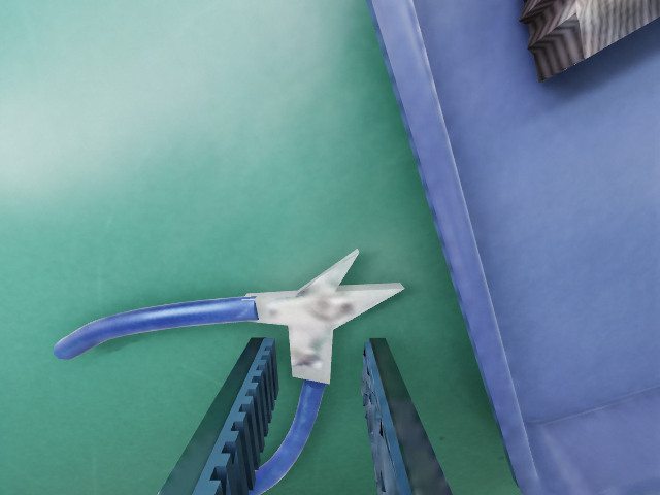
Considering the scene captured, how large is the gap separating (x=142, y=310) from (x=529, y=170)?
14.3 centimetres

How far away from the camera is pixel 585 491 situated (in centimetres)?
7.7

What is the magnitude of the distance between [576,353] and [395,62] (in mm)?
128

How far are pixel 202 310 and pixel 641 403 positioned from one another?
0.18m

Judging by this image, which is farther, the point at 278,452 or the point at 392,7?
the point at 278,452

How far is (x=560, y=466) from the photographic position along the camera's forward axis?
8.3 centimetres

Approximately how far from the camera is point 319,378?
0.08 metres

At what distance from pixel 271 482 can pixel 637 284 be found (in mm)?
172

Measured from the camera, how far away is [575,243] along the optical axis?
7.2 cm

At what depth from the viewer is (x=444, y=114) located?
6.2 cm

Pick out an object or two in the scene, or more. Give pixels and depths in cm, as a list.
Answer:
- blue-handled pliers (305,320): 7.5 cm

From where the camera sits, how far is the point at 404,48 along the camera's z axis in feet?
0.13

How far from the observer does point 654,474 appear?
0.07 metres

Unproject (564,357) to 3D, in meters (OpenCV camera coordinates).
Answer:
(0.098, 0.046, 0.084)

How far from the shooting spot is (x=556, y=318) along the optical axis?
80 millimetres

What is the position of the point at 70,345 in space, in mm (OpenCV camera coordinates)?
(-96, 36, 75)

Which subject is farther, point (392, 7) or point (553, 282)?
point (553, 282)
